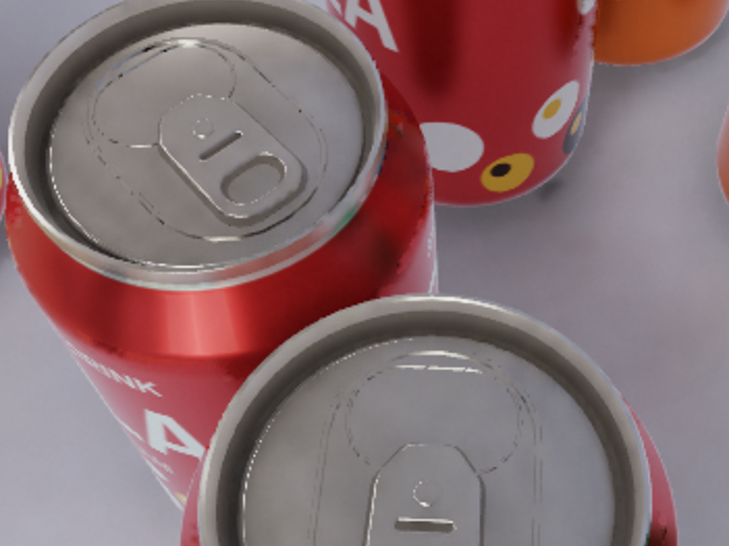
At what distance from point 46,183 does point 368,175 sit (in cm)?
4.7

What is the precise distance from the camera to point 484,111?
24.9cm

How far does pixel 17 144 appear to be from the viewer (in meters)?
0.162

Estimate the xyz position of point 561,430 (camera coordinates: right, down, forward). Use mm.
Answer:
(25, 20, 134)

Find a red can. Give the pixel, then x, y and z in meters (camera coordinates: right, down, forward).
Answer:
(426,493), at (0.008, 0.027, 0.130)

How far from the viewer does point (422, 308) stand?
0.468 feet

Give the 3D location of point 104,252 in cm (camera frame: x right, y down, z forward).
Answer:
(-3.5, -0.3, 15.6)

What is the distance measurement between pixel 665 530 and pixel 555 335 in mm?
29

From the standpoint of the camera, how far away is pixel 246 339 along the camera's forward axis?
15.4cm

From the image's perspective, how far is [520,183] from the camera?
0.903 feet

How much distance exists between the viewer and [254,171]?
161mm

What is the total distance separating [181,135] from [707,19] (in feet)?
0.610

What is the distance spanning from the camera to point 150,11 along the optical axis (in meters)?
0.176

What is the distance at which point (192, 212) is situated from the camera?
0.158m
